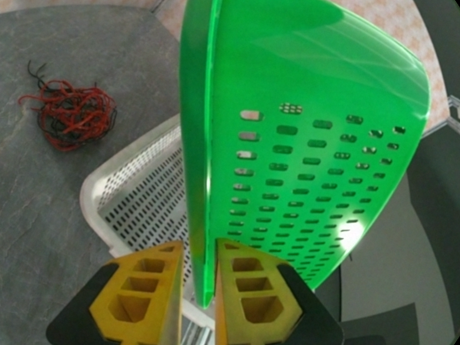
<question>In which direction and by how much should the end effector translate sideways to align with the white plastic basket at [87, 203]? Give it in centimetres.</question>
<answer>For the white plastic basket at [87, 203]: 10.1 cm to the left.</answer>
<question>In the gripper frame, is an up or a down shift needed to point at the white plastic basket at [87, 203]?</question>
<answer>In the end effector's frame, pointing straight at the white plastic basket at [87, 203] requires the gripper to move down.</answer>
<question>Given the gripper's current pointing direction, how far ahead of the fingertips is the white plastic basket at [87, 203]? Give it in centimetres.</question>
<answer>The white plastic basket at [87, 203]: 5.8 cm.</answer>
